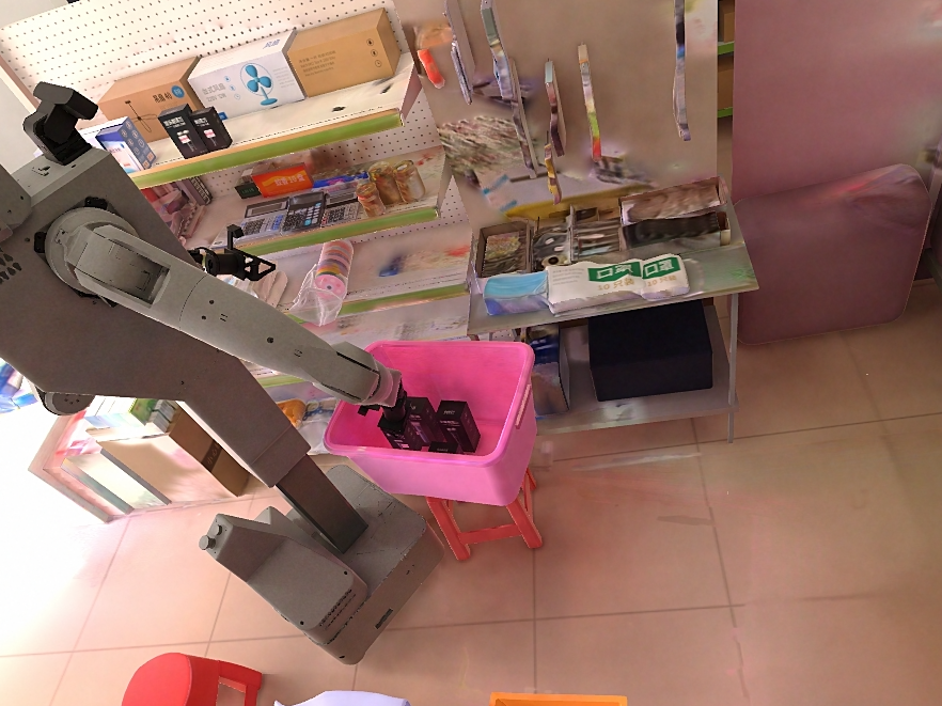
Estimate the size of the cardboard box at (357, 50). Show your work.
Actual size ≈ 28.5 cm
Edge pixels: (295, 68), (396, 39)
Size in the image = √((396 - 295)² + (68 - 39)²) = 105 px
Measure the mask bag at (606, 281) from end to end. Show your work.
Actual size ≈ 25.8 cm
Edge pixels: (548, 289), (642, 277)
Size in the image = √((642 - 548)² + (289 - 277)²) = 95 px
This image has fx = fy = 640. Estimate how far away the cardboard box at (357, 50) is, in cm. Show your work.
Depth = focal length · actual size / size in the image = 640 · 28.5 / 105 = 173.7 cm
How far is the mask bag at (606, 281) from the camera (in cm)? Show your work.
Depth = focal length · actual size / size in the image = 640 · 25.8 / 95 = 173.8 cm
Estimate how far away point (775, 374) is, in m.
2.40
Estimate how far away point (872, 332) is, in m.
2.40
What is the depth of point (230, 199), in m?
2.17
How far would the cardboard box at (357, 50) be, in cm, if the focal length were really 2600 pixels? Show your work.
Depth = focal length · actual size / size in the image = 2600 · 28.5 / 105 = 705.7 cm
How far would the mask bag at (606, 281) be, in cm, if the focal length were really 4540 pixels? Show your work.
Depth = focal length · actual size / size in the image = 4540 · 25.8 / 95 = 1233.0 cm
